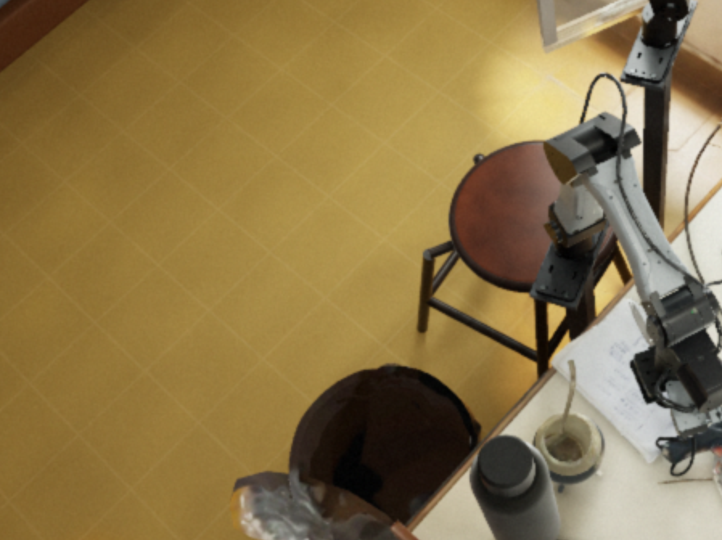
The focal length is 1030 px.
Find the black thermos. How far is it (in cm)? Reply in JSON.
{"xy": [537, 519], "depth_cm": 132.9}
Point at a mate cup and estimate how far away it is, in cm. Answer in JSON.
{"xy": [570, 468], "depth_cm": 143.0}
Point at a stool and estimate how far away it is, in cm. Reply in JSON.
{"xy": [478, 220], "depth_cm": 209.5}
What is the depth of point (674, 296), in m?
1.28
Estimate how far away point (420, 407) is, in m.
2.22
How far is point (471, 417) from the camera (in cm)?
198.6
